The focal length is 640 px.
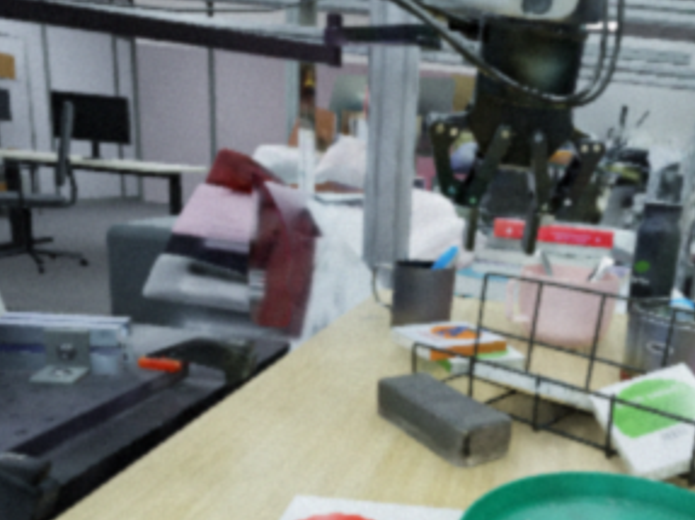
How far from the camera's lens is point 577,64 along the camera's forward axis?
0.445 metres

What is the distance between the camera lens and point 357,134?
236.5 cm

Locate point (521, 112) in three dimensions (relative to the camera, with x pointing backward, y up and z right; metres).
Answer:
(-0.473, 0.108, 0.131)

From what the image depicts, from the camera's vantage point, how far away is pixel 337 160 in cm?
150.7

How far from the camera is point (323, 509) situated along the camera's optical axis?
366 mm

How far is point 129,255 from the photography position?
1.547 m

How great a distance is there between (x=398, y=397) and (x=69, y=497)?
0.747 feet

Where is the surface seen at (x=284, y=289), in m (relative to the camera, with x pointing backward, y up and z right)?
(-1.143, -0.055, -0.091)

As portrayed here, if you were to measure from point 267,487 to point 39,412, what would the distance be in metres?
0.212

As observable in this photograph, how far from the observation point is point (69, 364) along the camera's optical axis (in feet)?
2.075

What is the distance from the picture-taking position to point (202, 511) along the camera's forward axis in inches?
15.54

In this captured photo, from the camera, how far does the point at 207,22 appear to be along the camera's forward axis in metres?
1.408
